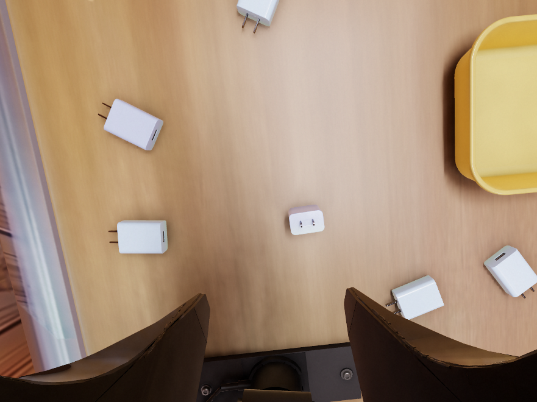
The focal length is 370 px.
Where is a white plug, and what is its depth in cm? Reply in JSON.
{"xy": [506, 262], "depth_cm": 42.7}
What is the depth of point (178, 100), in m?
0.411
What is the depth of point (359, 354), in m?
0.128
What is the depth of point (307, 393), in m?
0.365
